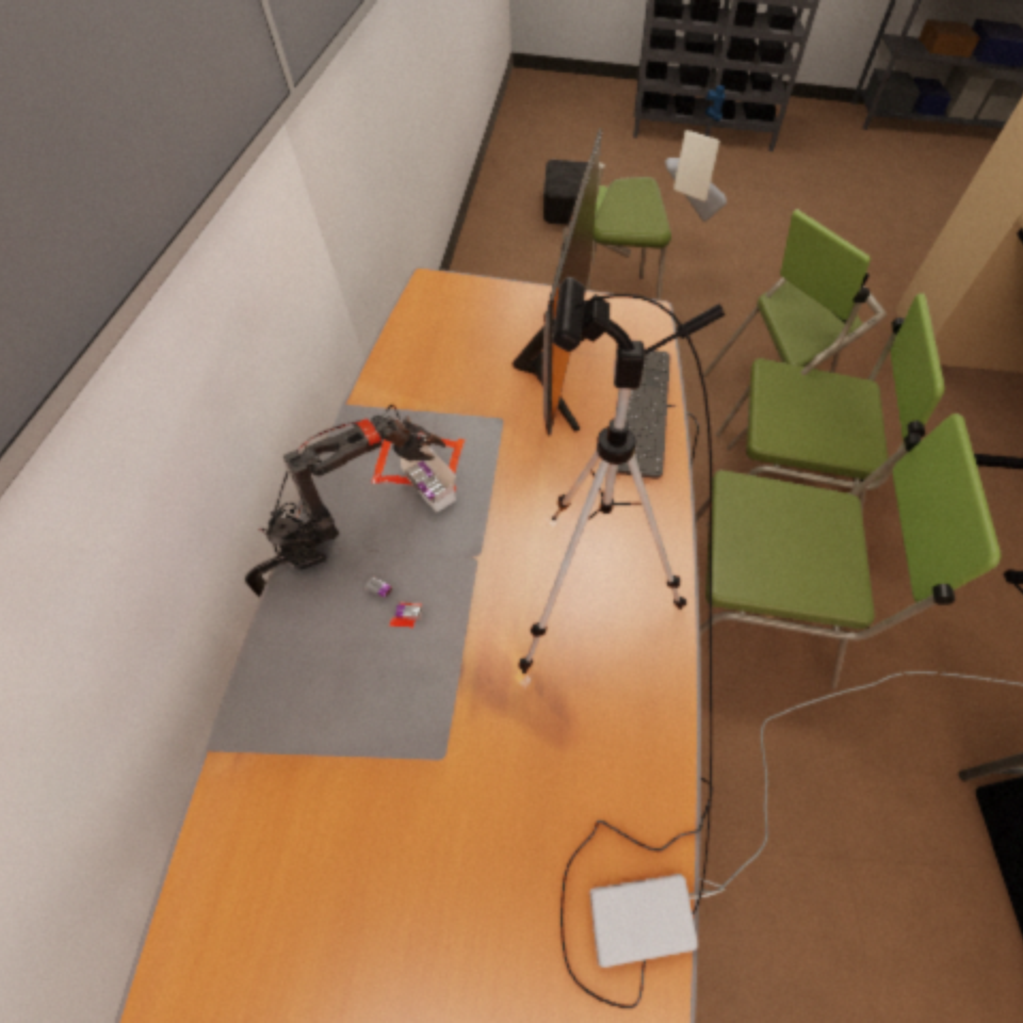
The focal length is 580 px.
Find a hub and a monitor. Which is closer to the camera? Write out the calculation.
Hub: pixel (666, 915), depth ≈ 86.9 cm
Monitor: pixel (538, 350), depth ≈ 145.6 cm
Depths: 86.9 < 145.6
Closer: hub
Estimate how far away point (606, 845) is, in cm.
93.8
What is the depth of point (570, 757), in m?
1.007
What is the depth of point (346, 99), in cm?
165.8
